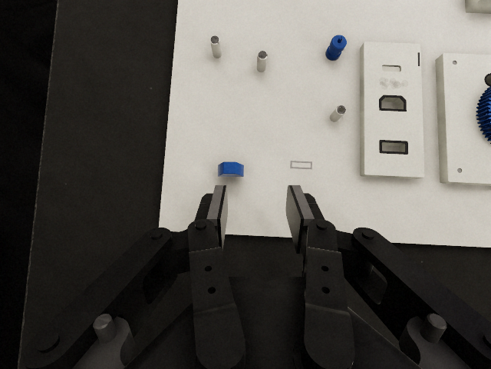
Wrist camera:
How far ahead of your fingertips is the spot at pixel x=91, y=268, counting only the way the gripper faces?
=> Roughly 0.020 m
What is the lateral distance, with direction, from the gripper tips to the small blue peg seen at x=334, y=51?
=> Right: 0.066 m
For the small blue block seen at x=237, y=167, what's the left/right correction for the gripper?
=> Left: 0.013 m
